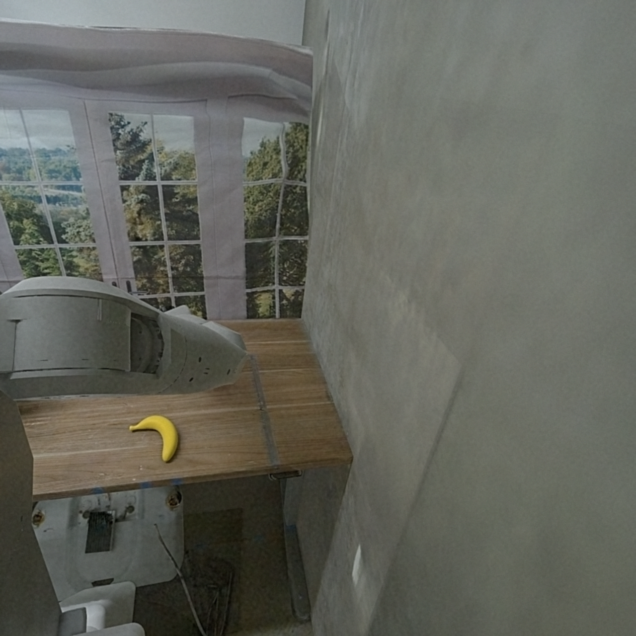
Q1. which of pixel <92, 17> and pixel <18, 50> does the camera see from farther away
A1. pixel <92, 17>

Q2. Tell me which of pixel <587, 526> and pixel <77, 119> is more distant from the lens.
A2. pixel <77, 119>

Q3. Work out how far pixel <18, 50> is from the yellow banana at <169, 431>. No need to be exact. Say it as you would aloud.
A3. one hundred seven centimetres

Q4. Let me know whether the yellow banana at <169, 431> is farther from the camera than 50 centimetres. (yes/no)
A4. yes

Q5. camera to pixel <65, 172> distance pls
No need to be exact. Say it as you would aloud.
A5. one hundred twenty-nine centimetres

